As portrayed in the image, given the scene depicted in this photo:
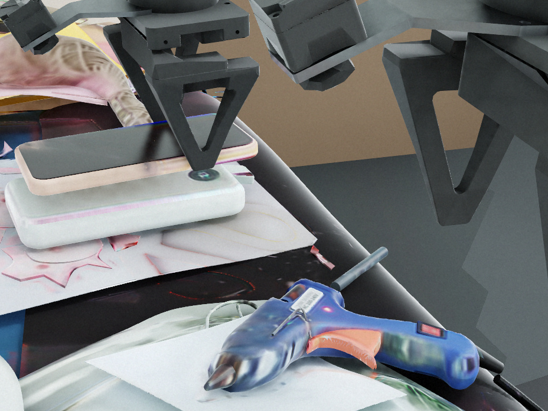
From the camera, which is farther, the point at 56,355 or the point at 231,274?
the point at 231,274

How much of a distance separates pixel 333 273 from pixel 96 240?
0.507ft

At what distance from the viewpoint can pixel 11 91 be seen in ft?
2.523

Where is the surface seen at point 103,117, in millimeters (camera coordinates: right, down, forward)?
(-148, -76, 759)

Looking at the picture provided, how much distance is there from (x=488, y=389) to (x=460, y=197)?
0.141 metres

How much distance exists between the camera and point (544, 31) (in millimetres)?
255

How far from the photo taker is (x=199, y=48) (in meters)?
2.371

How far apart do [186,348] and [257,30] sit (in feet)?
6.774

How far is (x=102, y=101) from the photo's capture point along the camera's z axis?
2.463ft

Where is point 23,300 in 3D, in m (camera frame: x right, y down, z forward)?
(-0.143, 0.054, 0.502)

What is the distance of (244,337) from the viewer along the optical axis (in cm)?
40.9

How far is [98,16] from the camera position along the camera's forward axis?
0.518m

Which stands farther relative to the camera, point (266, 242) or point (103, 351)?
point (266, 242)

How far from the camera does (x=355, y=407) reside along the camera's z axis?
377mm

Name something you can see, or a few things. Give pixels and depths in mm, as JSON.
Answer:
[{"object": "glue stick", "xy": [338, 285], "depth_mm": 519}, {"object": "blue glue gun", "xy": [343, 332], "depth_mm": 433}, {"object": "black phone", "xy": [131, 156], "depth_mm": 560}, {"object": "white paper", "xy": [328, 400], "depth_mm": 389}, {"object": "pink spiky cutout", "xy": [40, 262], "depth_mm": 537}]

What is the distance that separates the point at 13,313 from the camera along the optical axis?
19.99 inches

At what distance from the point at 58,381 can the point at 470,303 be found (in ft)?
5.569

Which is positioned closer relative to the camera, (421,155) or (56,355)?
(421,155)
